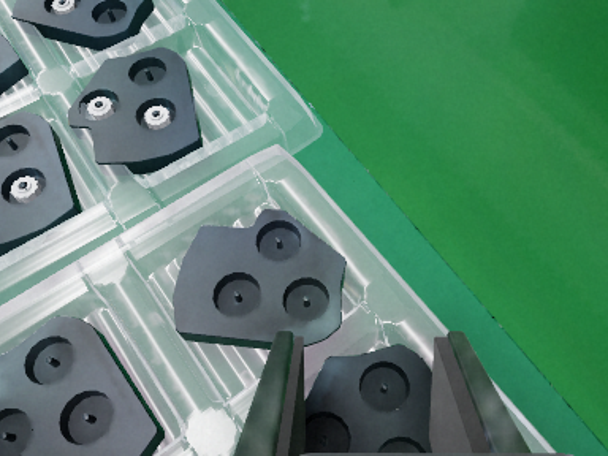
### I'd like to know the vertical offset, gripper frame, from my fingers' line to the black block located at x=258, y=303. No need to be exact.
0.01 m up.

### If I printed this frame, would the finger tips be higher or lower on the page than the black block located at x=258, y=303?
Lower.

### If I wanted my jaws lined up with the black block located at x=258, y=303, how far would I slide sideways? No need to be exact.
0.03 m to the left.

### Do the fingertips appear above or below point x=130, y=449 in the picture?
Above.

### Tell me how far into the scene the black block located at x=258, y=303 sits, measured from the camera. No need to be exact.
0.16 m.

